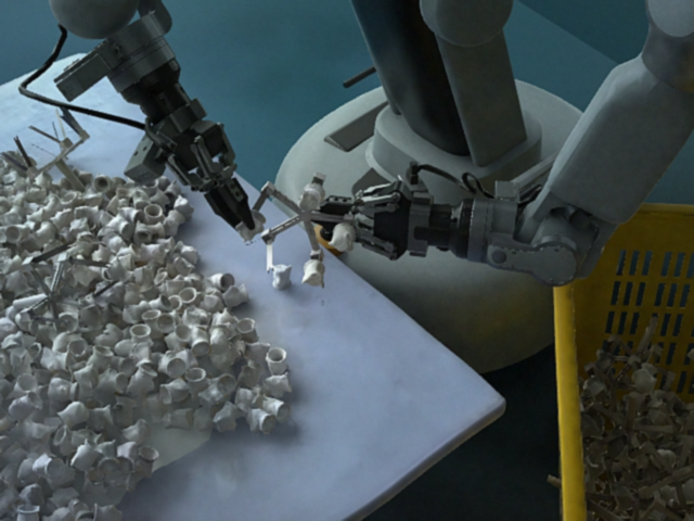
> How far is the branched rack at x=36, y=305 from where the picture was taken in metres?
1.39
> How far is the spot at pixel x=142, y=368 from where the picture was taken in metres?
1.39
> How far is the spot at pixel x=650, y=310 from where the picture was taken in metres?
1.81
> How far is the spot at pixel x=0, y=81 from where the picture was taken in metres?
2.62
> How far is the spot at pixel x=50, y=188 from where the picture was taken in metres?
1.70
